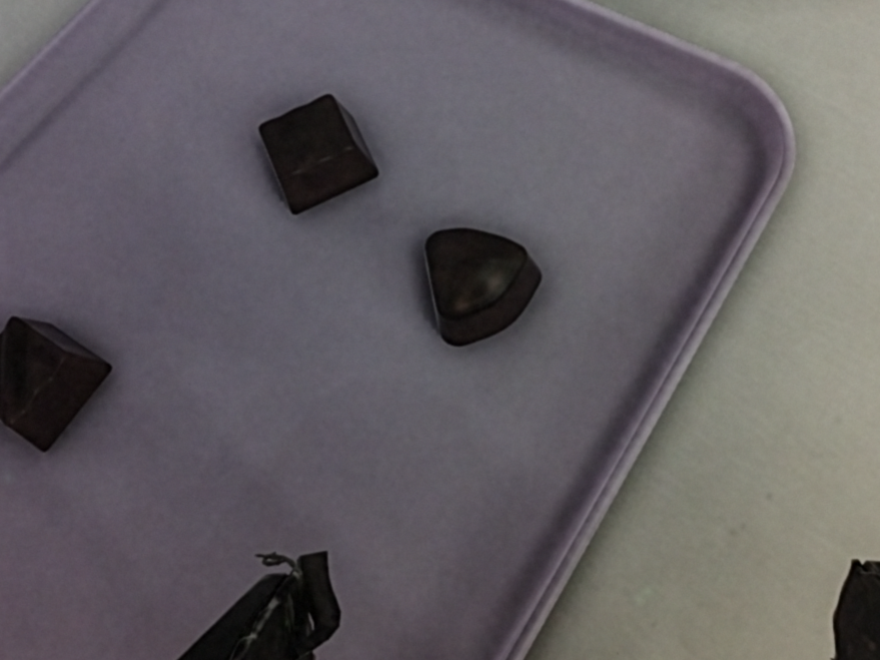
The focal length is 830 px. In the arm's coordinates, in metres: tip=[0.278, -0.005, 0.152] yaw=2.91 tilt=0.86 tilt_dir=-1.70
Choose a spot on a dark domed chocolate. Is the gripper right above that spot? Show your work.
Dark domed chocolate: pixel (478, 307)
Spot straight below the gripper: (603, 622)
Gap right in the image ≈ -0.027 m
Gap up in the image ≈ 0.071 m
Image right, in the arm's axes = (cos(yaw), sin(yaw)) = (cos(2.91), sin(2.91)) = (-0.973, 0.230)
Image up, in the arm's axes = (-sin(yaw), cos(yaw)) = (-0.230, -0.973)
Move = gap right × image right + gap up × image up = -0.027 × (-0.973, 0.230) + 0.071 × (-0.230, -0.973) = (0.010, -0.075) m
Goal = tip + move = (0.278, -0.005) + (0.010, -0.075) = (0.288, -0.080) m
Length of the move = √(0.010² + (-0.075)²) = 0.076 m
Lined up (within 0.02 m)? 0.076 ≥ 0.02, so no
